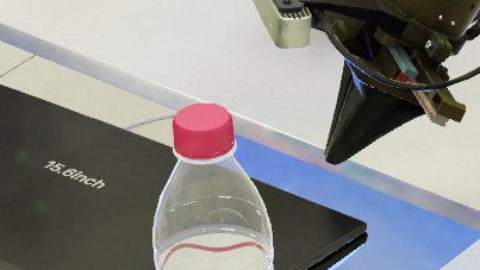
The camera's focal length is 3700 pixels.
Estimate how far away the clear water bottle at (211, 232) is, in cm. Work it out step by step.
True size ~ 6.4 cm
Edge pixels: (152, 236), (271, 230)
Size in the image = sqrt((271 - 152)**2 + (236 - 230)**2) = 119 px
Depth = focal length * true size / size in the image = 3700 * 6.4 / 119 = 199.0 cm
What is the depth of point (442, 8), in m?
2.225
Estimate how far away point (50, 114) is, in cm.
239.9
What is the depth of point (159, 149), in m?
2.349
